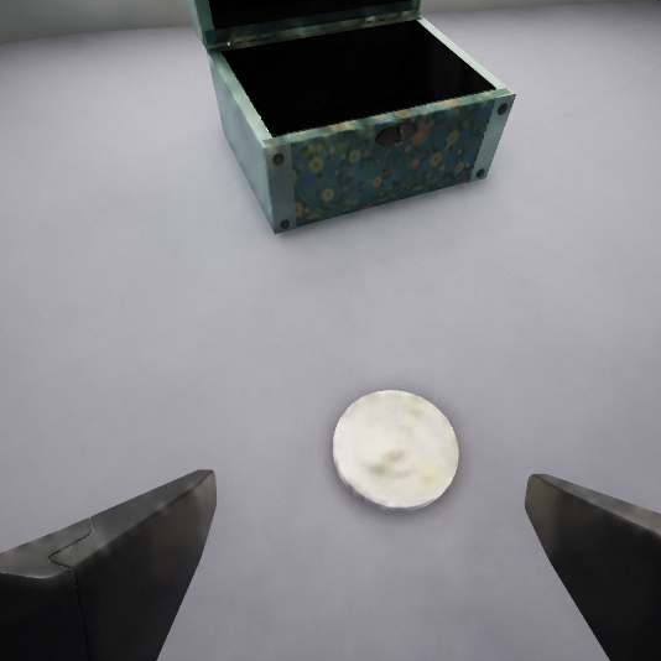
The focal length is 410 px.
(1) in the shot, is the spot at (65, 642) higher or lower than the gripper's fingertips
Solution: lower
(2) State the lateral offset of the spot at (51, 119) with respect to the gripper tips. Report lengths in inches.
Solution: 9.0 inches to the left
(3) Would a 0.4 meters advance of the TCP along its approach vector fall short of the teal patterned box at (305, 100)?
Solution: no
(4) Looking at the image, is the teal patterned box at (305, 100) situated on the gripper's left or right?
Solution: left
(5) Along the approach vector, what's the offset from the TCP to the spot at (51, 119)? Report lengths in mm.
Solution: about 271 millimeters
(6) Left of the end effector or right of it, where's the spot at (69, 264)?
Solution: left
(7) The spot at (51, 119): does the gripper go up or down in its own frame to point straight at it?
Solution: up
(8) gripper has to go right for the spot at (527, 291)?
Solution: yes
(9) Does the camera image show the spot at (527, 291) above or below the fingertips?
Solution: above
